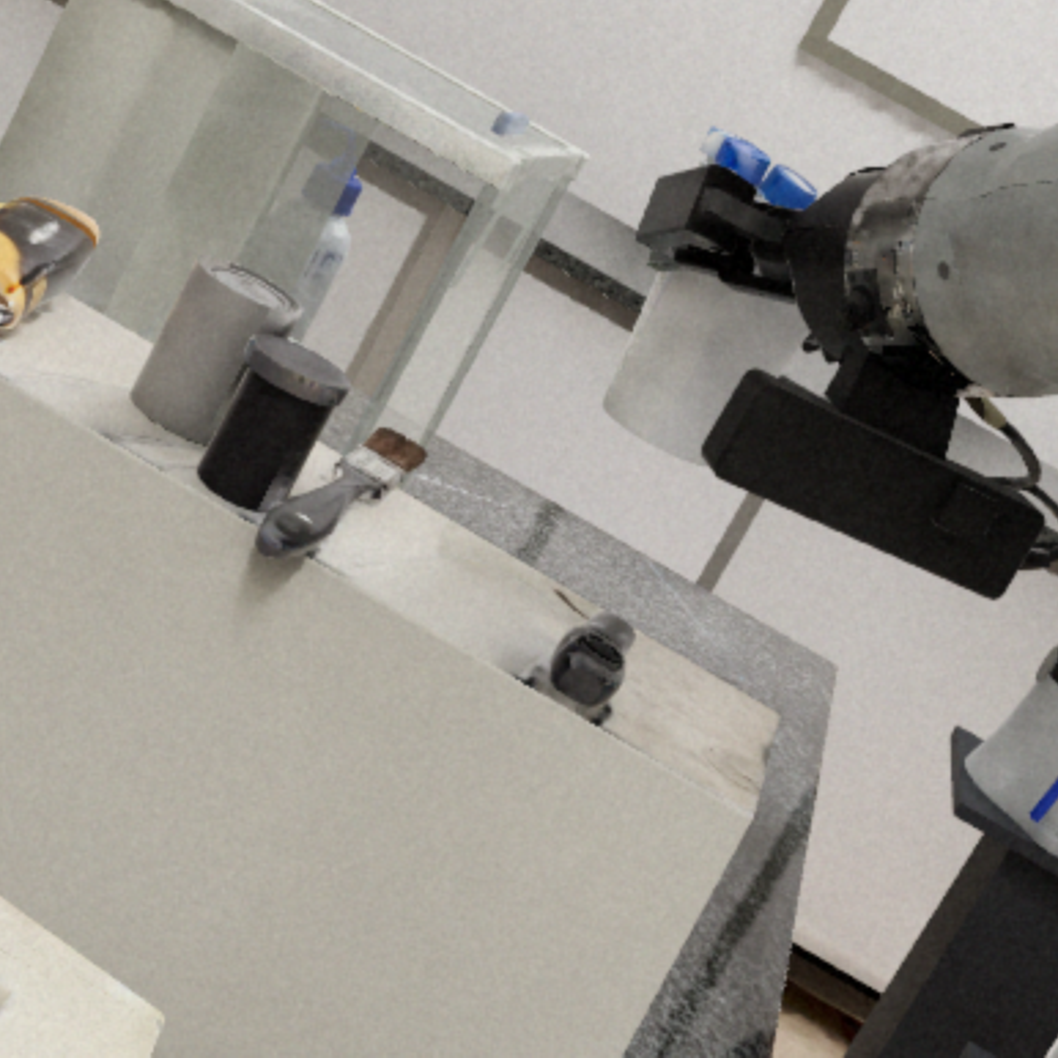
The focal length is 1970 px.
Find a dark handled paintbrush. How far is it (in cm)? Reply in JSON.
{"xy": [352, 475], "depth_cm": 74.4}
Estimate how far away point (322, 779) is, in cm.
67.5
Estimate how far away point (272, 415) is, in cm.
66.4
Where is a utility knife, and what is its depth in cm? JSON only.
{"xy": [28, 237], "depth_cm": 75.5}
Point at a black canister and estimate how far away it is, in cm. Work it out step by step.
Location: (289, 426)
Endpoints: (231, 503), (289, 392)
Span in pixels = sqrt((289 - 231)^2 + (503 - 392)^2) = 125 px
Actual span: about 4.4 cm
Depth = focal length * actual span / span in pixels = 1970 * 4.4 / 125 = 69.3 cm
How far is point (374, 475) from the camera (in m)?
0.754
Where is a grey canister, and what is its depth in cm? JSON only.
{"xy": [179, 401], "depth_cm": 70.1}
